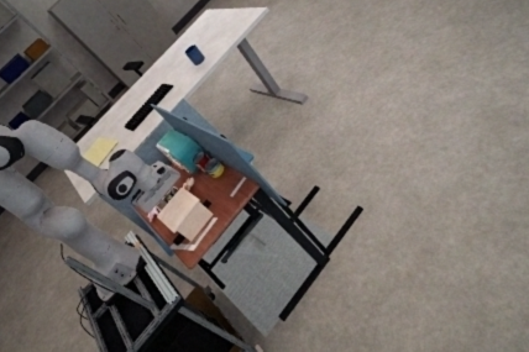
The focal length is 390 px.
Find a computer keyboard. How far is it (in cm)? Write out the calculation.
Pixel: (134, 124)
Edges: (127, 129), (168, 84)
Size in the image = √((168 - 127)² + (129 - 84)²) = 61 px
Real size ≈ 36.0 cm
Depth = focal length · real size / size in the image = 390 · 36.0 / 61 = 230.2 cm
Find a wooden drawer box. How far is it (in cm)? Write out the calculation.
Pixel: (178, 215)
Edges: (168, 202), (200, 229)
Size in the image = √((200 - 168)² + (229 - 202)²) = 42 px
Real size ≈ 16.8 cm
Depth = focal length · real size / size in the image = 390 · 16.8 / 42 = 156.0 cm
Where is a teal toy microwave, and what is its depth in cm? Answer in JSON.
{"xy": [177, 152], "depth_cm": 165.0}
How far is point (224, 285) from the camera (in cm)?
210.2
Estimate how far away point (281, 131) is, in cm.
269.6
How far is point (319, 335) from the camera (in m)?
1.669
